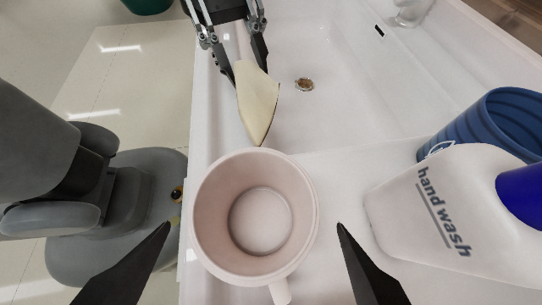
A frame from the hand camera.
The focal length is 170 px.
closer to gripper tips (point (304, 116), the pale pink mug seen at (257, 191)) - The pale pink mug.
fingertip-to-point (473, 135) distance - 20.3cm.
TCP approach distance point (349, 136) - 28.7cm.
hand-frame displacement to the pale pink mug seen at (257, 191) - 0.5cm to the left / 4.6cm down / 6.4cm forward.
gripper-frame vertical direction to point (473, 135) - Up.
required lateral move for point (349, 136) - Right.
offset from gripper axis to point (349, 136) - 20.0cm to the right / 7.8cm down.
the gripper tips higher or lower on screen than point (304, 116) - Lower.
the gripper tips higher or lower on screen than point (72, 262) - Higher.
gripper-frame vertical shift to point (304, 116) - 4.5cm down.
